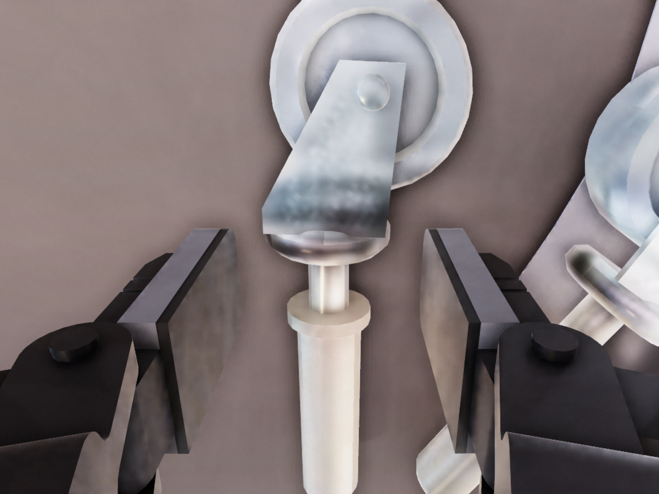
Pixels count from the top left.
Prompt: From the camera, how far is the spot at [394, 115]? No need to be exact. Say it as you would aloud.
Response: Nine centimetres

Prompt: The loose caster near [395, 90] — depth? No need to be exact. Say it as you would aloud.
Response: Nine centimetres

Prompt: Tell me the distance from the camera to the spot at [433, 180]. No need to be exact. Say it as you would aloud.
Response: Twelve centimetres

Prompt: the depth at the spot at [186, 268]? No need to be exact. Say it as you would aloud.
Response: Eight centimetres

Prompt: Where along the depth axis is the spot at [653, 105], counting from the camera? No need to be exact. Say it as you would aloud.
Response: Nine centimetres

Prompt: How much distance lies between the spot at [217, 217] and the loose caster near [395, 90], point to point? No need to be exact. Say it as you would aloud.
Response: Five centimetres

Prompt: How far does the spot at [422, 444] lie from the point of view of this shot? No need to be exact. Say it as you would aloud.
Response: Fourteen centimetres

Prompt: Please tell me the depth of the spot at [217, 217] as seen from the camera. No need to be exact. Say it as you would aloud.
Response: Twelve centimetres

